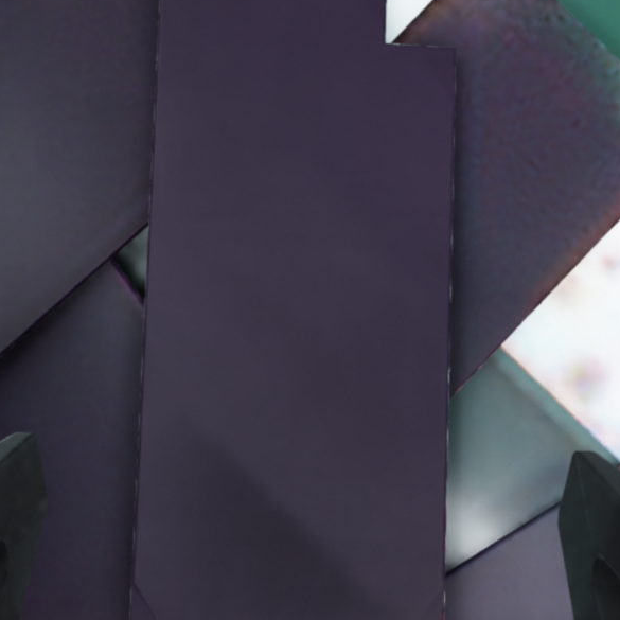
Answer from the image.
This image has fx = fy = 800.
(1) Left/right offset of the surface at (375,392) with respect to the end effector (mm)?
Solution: right: 13 millimetres
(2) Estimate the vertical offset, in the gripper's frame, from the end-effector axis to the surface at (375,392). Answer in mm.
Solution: down: 20 millimetres
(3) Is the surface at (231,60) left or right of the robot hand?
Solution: left
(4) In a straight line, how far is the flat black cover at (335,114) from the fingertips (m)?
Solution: 0.083 metres
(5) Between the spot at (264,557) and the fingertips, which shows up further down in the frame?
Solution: the spot at (264,557)
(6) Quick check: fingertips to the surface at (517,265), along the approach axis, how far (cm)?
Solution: 6.7 centimetres
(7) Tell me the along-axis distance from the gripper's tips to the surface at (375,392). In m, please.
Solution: 0.046 metres
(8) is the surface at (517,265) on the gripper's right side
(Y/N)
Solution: Y
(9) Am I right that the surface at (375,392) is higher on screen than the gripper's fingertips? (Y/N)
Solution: Y
